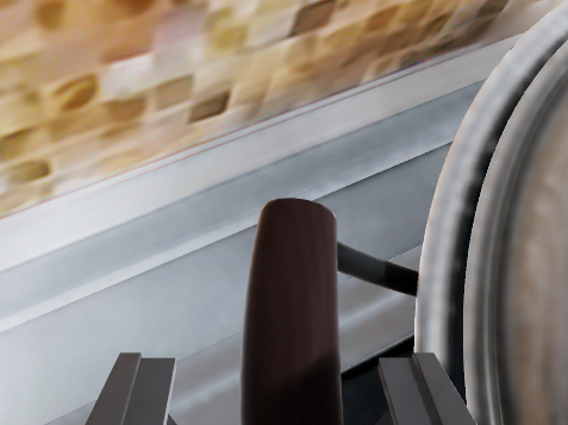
sensor-to-pixel x=311, y=32 distance (centimetres) = 30.4
pixel x=162, y=170 depth (from camera) (centimetres) = 33.9
depth to pixel x=62, y=220 (centimetres) = 31.7
dist pixel x=162, y=170 to pixel x=7, y=20 (centimetres) = 13.8
measured depth of pixel x=7, y=20 (centimetres) = 20.8
pixel x=538, y=329 distance from pixel x=311, y=32 (centimetres) = 16.0
pixel x=52, y=48 camera depth (centimetres) = 22.8
